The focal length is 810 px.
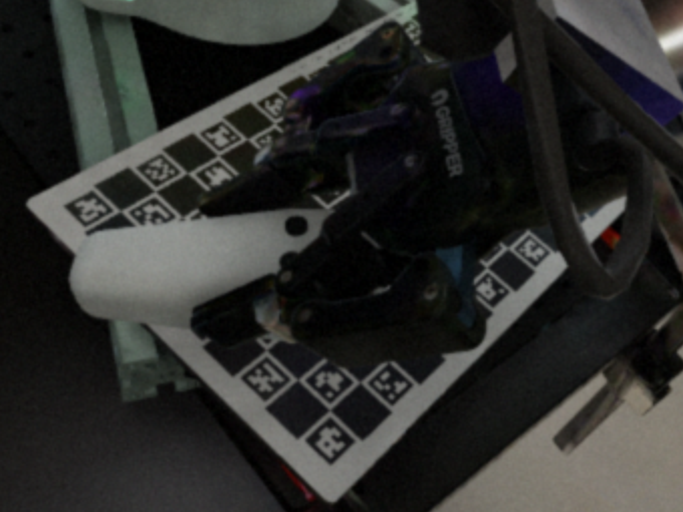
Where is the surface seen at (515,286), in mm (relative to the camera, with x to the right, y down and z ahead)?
(92, 16, 422)

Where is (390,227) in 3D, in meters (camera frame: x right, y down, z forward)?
(0.017, -0.009, 0.268)

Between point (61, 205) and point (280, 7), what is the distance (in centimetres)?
17.4

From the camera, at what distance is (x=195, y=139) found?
44.0 cm

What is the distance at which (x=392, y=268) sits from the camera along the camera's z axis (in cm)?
28.7

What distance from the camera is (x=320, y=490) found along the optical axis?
1.123ft

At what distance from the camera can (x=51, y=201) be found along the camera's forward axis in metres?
0.402

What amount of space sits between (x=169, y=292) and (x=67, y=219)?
0.110 m

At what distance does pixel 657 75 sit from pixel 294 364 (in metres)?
0.250

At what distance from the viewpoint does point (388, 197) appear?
0.265m

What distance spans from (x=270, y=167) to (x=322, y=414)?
0.373 feet

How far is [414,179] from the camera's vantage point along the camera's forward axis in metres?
0.264

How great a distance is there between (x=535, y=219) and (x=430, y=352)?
54 mm

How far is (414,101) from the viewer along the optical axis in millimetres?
289

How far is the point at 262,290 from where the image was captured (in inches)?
11.32

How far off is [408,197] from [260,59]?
0.314m

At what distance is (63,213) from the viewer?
15.70 inches

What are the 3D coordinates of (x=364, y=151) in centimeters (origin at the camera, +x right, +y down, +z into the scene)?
(0.9, -3.7, 29.2)
